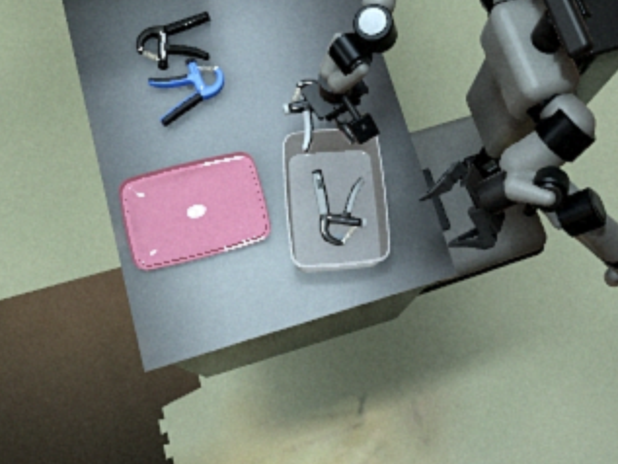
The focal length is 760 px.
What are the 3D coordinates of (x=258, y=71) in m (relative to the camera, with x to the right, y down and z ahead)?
(-0.105, -0.336, 1.586)

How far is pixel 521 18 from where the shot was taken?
1.279 metres

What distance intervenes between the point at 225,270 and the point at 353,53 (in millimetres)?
520

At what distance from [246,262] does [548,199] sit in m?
0.632

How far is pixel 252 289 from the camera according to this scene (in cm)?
148.2

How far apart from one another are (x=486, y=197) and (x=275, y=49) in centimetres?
66.1

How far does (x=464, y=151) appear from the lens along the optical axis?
2295 mm

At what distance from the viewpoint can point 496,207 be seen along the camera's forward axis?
1.143m

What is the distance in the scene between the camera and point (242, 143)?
60.99 inches

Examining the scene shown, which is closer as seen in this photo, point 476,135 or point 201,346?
point 201,346

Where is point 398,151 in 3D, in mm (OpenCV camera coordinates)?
(184, -167, 1547)

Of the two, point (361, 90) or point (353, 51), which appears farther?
point (361, 90)

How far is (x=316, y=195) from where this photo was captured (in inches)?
58.85

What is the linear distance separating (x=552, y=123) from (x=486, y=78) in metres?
0.268

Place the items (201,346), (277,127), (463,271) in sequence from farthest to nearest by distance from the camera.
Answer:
(463,271), (277,127), (201,346)

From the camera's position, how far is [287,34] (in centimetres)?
160.6

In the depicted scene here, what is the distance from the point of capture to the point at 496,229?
115.4 cm
